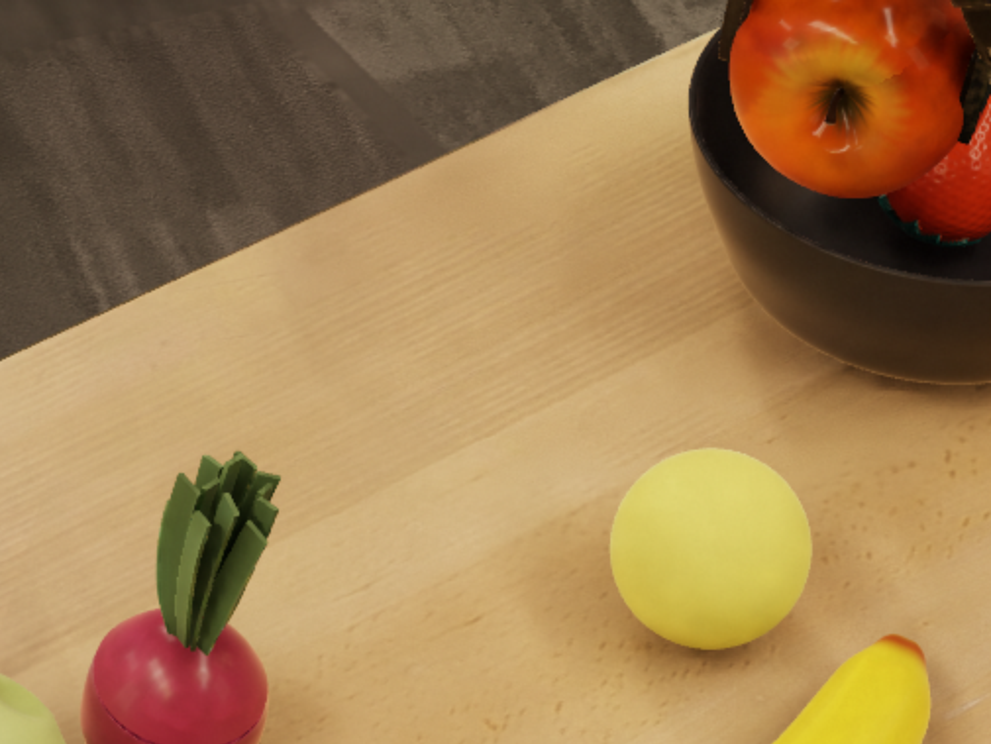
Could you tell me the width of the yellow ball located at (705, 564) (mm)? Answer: 59 millimeters
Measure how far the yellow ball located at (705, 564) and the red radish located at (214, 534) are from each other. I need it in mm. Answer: 162 millimeters
